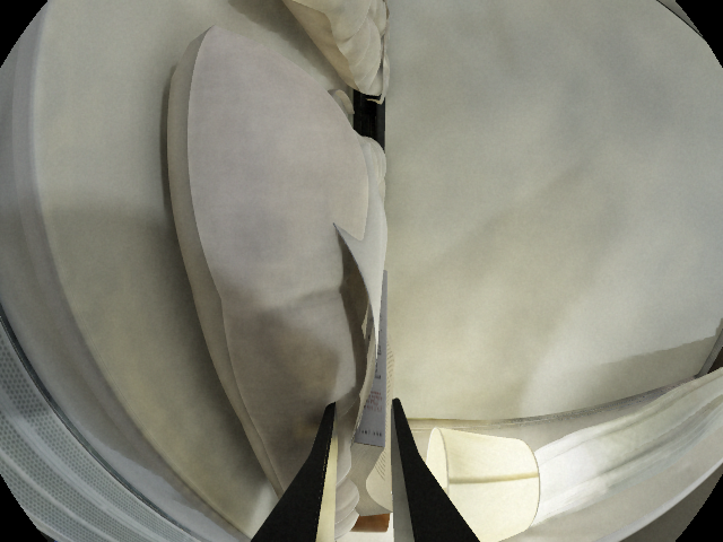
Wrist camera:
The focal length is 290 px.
> Check which of the surface at (245, 73) and the white curtain near (569, 474) is farther from the camera.
The white curtain near (569, 474).
> Which object has the greater depth, the surface at (97, 456) or the surface at (339, 289)?
The surface at (97, 456).
> Quick one: depth of the surface at (354, 315)? Measure in centimetres. Say it as you would aloud.
Eleven centimetres.
> If I'm looking through this camera, how far away is the surface at (315, 235)? Measure in centimetres. Say it as you would aloud.
Eight centimetres.
> The surface at (303, 18) — depth? Measure in centimetres. Say it as you would aloud.
Thirteen centimetres.
> What's the depth to the surface at (259, 374)? Measure in centimetres. Say it as you would aloud.
Eight centimetres.
> What is the direct line distance between the surface at (315, 235) and the white curtain near (569, 474)? Measure in centimetres. Say it as you would aloud.
Sixty-seven centimetres.
